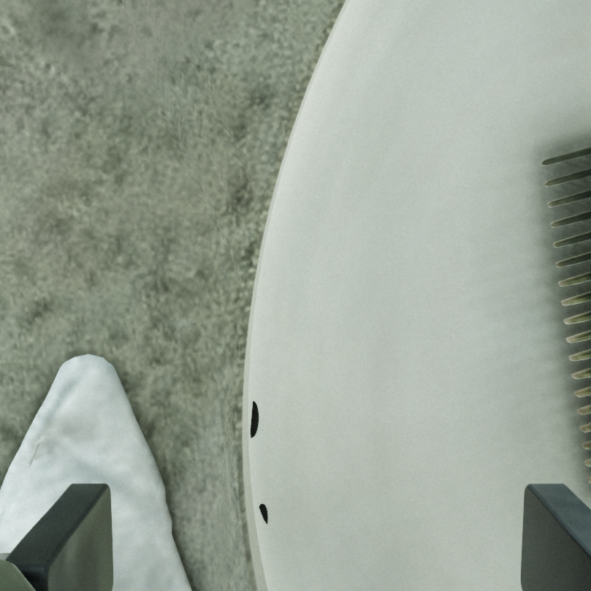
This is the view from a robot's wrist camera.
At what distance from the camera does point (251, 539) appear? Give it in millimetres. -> 210 millimetres.
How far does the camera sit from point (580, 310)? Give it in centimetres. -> 32.5 centimetres.
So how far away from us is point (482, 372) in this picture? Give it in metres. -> 0.316 metres.
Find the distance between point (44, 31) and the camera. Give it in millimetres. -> 184 millimetres.
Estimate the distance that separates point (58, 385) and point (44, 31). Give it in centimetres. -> 8.7 centimetres.
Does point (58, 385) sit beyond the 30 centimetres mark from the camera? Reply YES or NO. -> NO.
